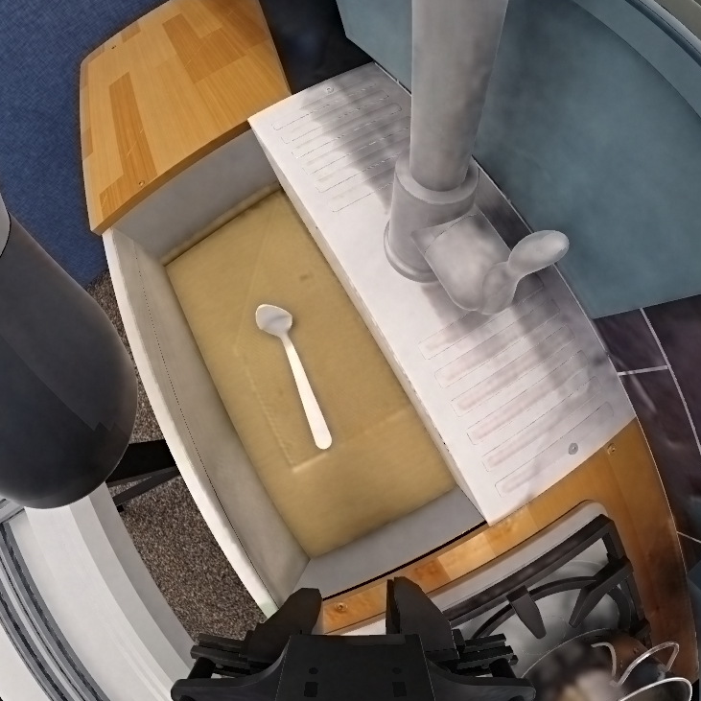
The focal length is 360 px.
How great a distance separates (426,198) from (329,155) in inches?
4.78

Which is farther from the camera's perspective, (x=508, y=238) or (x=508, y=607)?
(x=508, y=238)

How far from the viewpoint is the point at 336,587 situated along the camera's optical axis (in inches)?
7.77

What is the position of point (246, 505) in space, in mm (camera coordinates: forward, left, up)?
(244, 77, -116)

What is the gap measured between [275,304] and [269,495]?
0.168 metres

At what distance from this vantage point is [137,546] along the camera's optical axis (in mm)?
728

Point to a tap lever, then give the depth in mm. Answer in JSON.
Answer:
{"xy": [487, 260], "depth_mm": 134}

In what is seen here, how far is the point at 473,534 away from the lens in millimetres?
178

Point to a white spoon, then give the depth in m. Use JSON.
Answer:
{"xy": [274, 324], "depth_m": 0.302}

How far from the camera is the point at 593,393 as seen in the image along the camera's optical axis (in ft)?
0.578

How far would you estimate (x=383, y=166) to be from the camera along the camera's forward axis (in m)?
0.210

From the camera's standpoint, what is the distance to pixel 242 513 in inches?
9.12

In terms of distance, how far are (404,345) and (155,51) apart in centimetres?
43.6

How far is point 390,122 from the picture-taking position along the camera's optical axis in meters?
0.215

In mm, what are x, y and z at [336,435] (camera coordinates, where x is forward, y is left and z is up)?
(289, 12, -70)

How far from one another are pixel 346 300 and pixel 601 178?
0.779ft

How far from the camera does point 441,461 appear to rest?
10.92 inches

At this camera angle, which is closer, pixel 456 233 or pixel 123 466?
pixel 456 233

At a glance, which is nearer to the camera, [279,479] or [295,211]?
[279,479]
